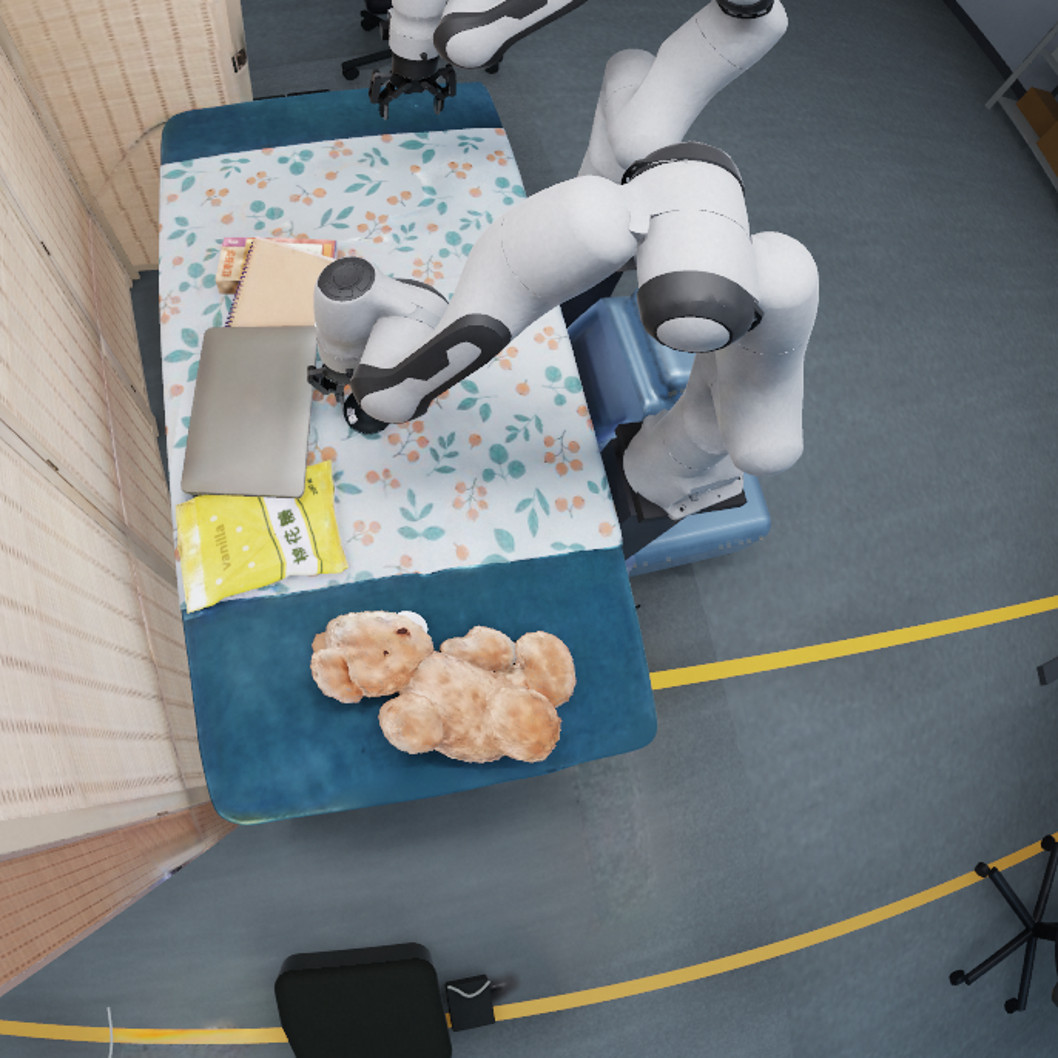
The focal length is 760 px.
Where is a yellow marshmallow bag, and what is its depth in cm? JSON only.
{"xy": [229, 539], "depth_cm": 114.3}
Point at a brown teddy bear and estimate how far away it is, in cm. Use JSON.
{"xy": [452, 682], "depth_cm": 105.3}
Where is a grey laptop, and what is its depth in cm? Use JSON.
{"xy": [222, 451], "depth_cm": 115.8}
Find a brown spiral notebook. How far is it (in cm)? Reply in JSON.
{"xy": [266, 298], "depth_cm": 122.0}
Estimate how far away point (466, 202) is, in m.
1.354
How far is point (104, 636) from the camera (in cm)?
98.9
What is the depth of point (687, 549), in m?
1.714
